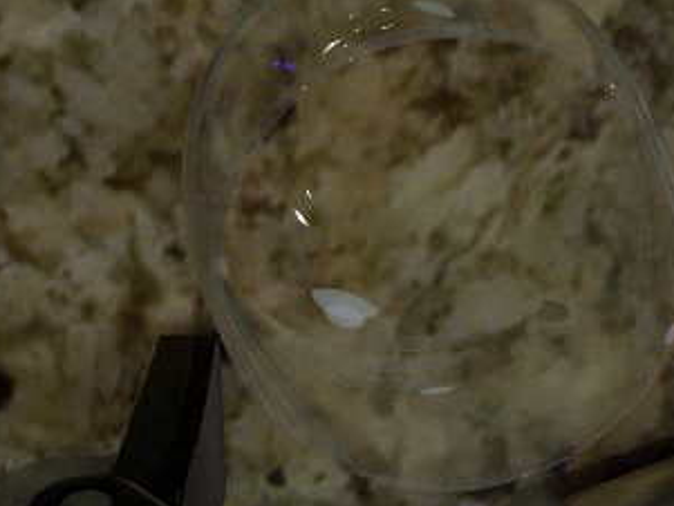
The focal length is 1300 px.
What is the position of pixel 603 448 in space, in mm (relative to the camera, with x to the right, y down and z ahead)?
(61, 45, 299)

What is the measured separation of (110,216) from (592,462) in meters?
0.123

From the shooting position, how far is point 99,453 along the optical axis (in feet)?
0.969

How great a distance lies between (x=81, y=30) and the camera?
0.271 m

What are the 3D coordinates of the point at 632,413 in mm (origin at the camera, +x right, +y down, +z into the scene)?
(68, 37, 297)

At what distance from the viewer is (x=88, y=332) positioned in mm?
288

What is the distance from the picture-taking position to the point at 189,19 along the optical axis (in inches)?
10.66

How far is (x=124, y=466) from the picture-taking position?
12.4 centimetres

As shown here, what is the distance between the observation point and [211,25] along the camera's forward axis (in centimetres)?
27.1

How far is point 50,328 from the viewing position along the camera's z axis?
287mm

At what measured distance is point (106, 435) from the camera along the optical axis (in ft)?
0.965

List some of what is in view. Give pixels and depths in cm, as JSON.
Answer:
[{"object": "drinking glass", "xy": [363, 204], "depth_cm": 27.4}]
